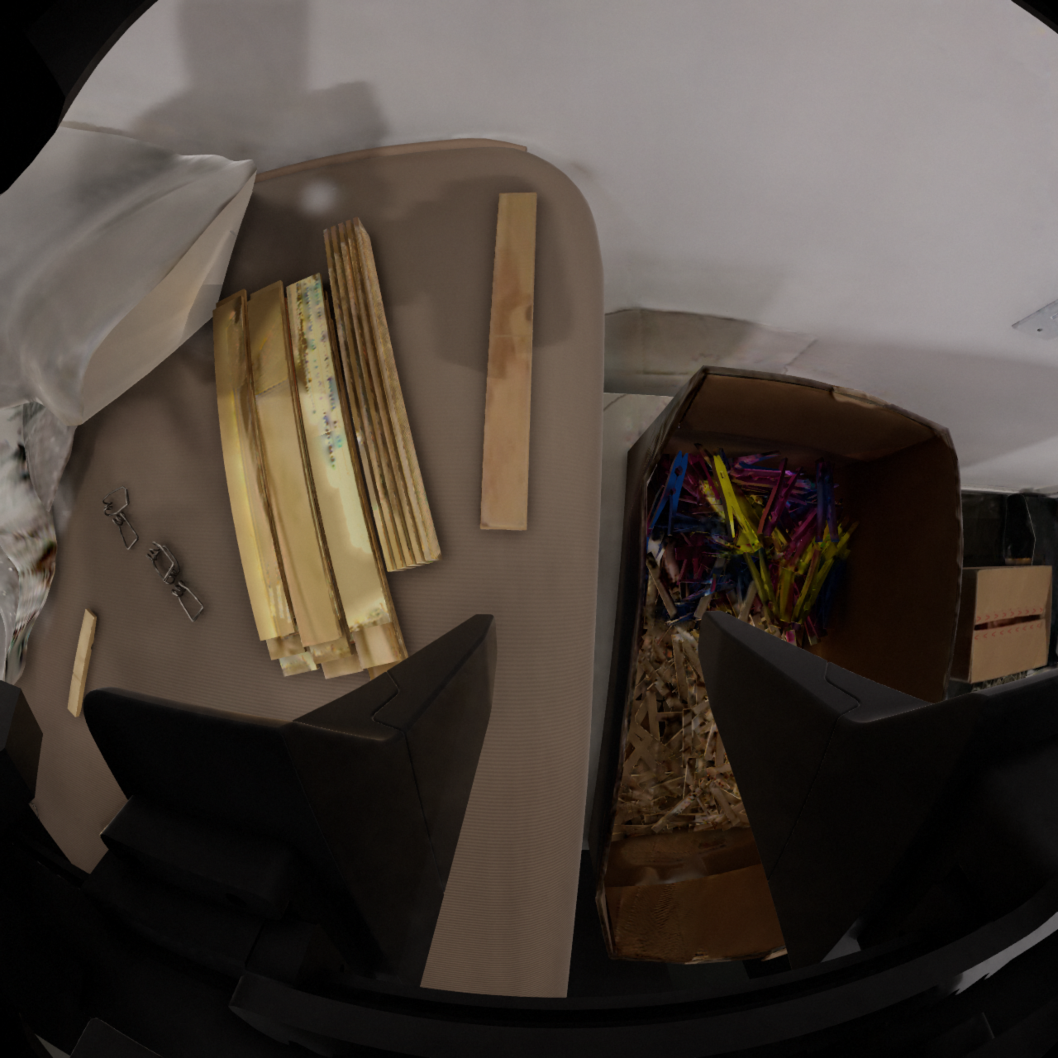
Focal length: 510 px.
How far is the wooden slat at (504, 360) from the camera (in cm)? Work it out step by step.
Real size ≈ 1.9 cm
Edges: (487, 360), (531, 361)
Size in pixels = √((531 - 487)² + (361 - 360)²) = 44 px
Distance = focal length · real size / size in pixels = 510 · 1.9 / 44 = 22.0 cm
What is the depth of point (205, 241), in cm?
15.0
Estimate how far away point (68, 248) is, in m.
0.118
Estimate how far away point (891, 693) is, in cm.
5.6
